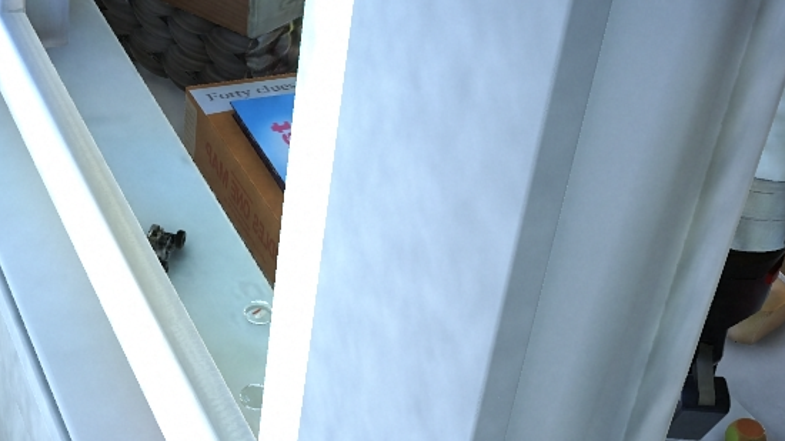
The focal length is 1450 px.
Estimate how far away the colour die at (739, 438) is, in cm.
88.4
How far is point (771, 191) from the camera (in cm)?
73.3
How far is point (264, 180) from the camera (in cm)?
99.1
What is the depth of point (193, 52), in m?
1.134
